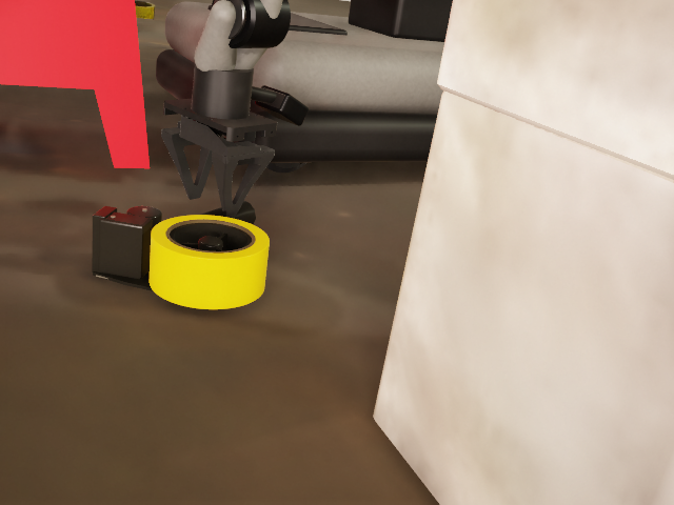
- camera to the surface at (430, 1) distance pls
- 113.3 centimetres.
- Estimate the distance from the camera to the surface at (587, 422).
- 33.1 centimetres.
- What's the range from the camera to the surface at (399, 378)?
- 48.1 centimetres.
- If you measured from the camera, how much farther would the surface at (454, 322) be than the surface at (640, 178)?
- 12.3 centimetres.
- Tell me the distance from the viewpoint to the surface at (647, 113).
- 29.6 centimetres.
